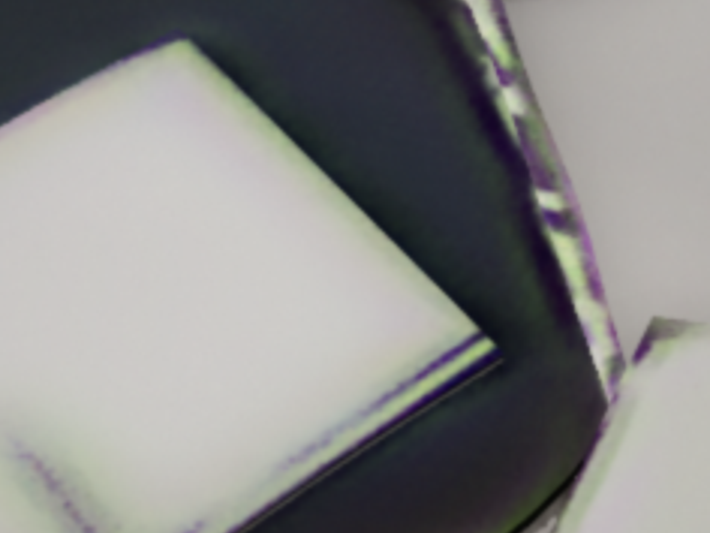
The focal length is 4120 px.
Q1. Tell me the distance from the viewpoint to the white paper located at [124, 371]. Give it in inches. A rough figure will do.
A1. 29

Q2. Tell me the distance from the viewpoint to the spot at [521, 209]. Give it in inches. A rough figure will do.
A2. 31

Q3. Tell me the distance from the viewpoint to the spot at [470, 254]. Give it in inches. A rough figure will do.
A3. 30

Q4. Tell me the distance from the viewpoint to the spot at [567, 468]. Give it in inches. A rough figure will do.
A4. 29

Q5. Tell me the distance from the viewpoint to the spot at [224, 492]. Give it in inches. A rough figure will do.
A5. 29

